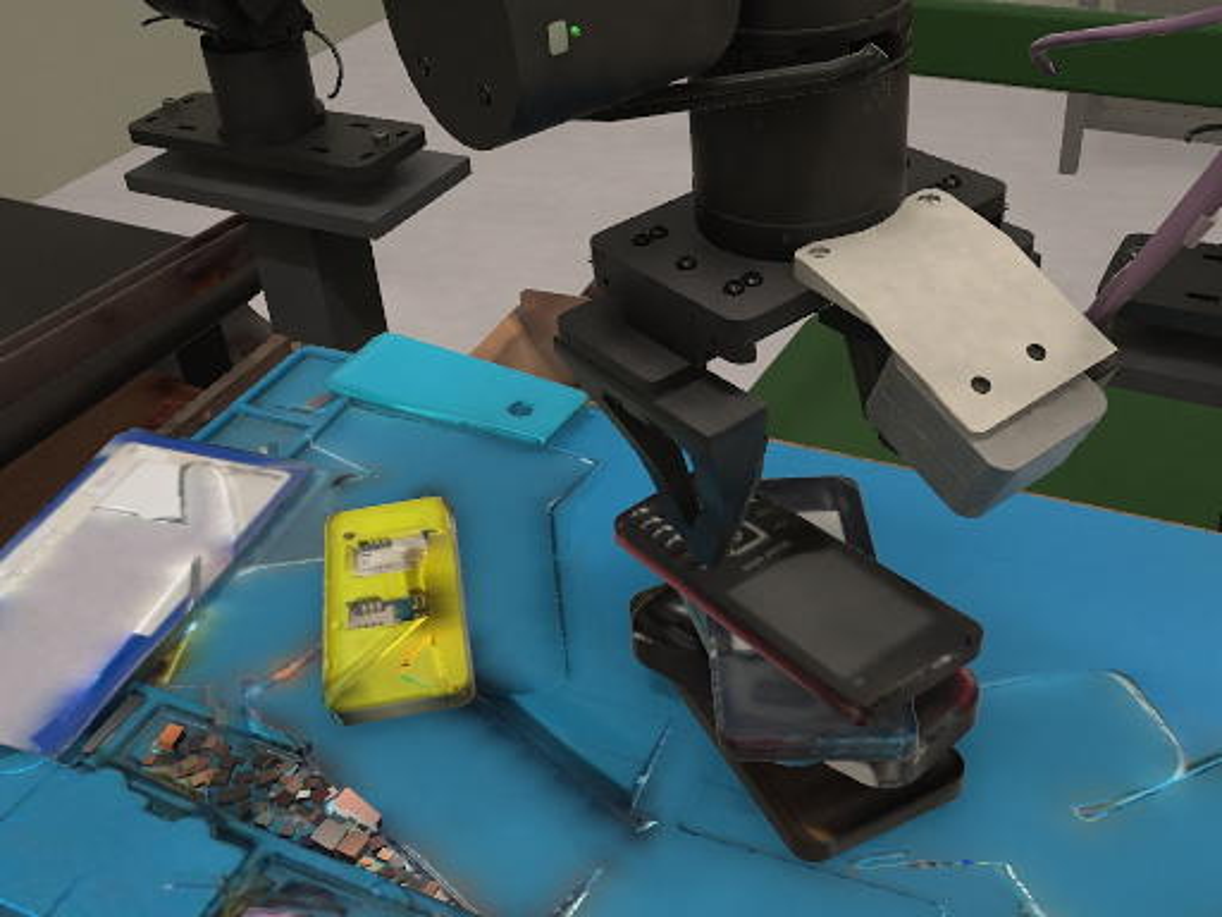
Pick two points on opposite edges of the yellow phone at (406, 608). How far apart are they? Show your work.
Real span ≈ 5.6 cm
Endpoints: (322, 619), (465, 602)
Span in the image = √((465 - 322)² + (619 - 602)²) = 144 px
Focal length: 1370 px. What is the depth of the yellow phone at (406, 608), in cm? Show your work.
Depth = focal length × real span / span in the image = 1370 × 5.6 / 144 = 53.3 cm
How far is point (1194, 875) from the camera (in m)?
0.423
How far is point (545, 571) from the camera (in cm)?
56.5
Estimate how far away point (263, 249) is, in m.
0.918
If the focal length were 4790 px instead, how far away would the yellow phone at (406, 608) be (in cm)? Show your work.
Depth = focal length × real span / span in the image = 4790 × 5.6 / 144 = 186.3 cm
